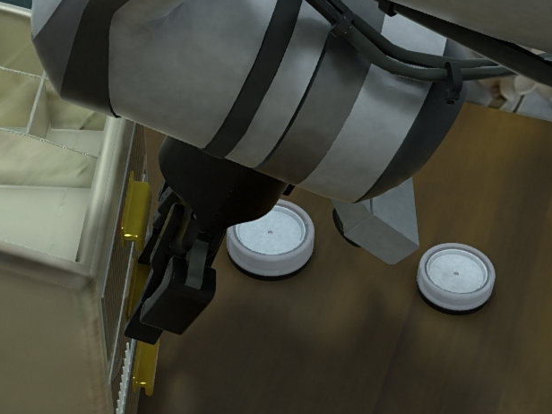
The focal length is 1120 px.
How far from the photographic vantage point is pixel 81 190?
649 mm

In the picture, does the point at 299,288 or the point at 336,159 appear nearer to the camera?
the point at 336,159

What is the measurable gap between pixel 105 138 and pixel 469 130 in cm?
49.8

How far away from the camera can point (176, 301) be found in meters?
0.628

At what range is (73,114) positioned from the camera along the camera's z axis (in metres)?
0.680

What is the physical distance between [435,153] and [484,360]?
0.773 feet

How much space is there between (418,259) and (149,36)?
55.3 centimetres

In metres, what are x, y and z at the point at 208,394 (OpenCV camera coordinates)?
(-0.050, 0.139, 0.828)

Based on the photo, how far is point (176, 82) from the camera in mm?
437

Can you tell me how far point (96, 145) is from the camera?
678mm

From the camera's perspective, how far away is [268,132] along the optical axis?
0.450 meters

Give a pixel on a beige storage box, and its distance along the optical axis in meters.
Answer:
(4, 261), 0.564 meters

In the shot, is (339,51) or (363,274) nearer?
(339,51)

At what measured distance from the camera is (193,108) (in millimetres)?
445

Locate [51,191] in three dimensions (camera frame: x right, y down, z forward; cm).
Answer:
(-13.2, -0.9, 64.8)

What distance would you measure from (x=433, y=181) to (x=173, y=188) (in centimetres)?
42.9

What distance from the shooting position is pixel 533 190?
1002 mm
